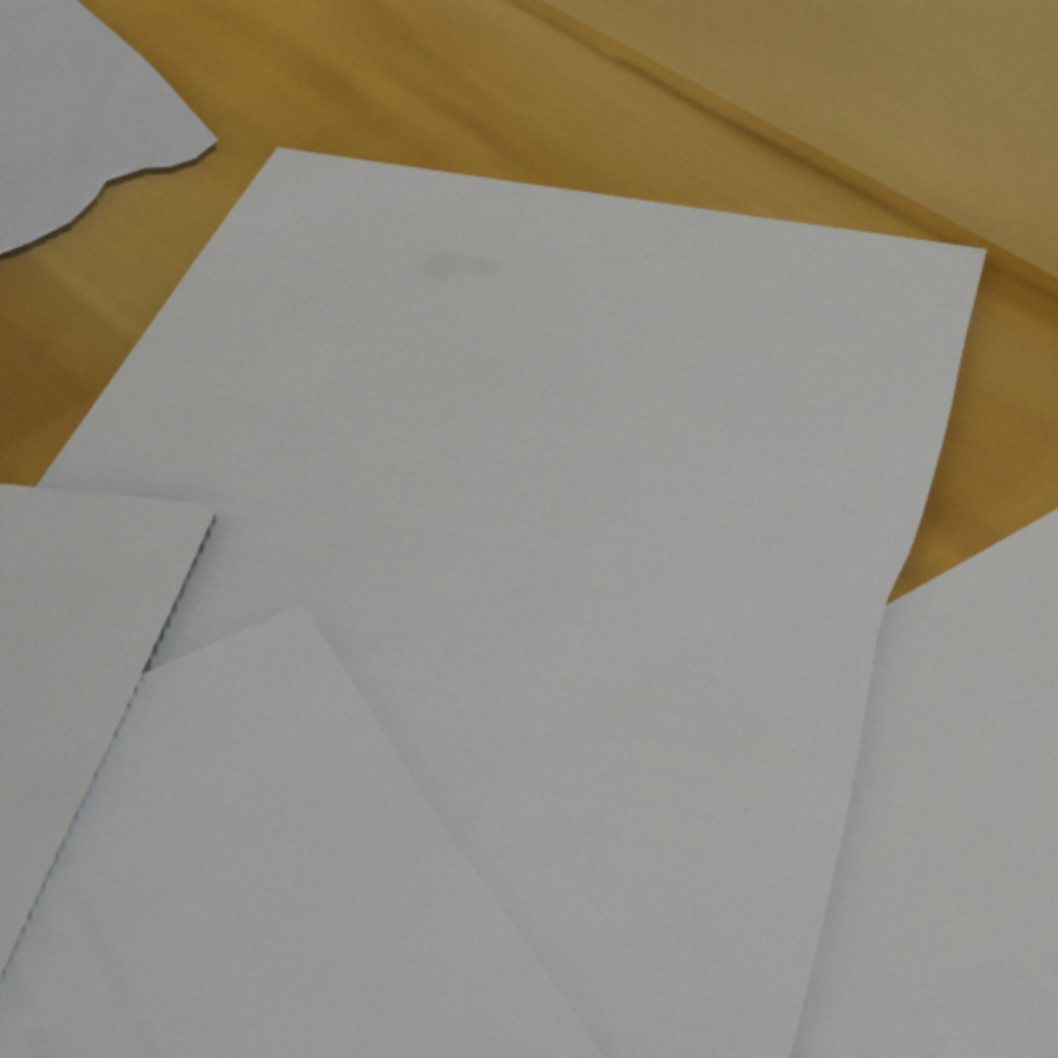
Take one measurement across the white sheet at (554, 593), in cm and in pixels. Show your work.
Real size ≈ 20.7 cm
Opposite edges: (49, 467), (870, 672)
Apparent size = √((870 - 49)² + (672 - 467)²) = 846 px
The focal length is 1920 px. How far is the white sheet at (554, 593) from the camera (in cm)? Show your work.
Depth = focal length × real size / apparent size = 1920 × 20.7 / 846 = 47.0 cm
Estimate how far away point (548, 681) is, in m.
0.420
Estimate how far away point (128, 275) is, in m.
0.524
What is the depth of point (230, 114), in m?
0.580
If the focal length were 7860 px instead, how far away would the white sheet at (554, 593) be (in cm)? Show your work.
Depth = focal length × real size / apparent size = 7860 × 20.7 / 846 = 192.3 cm
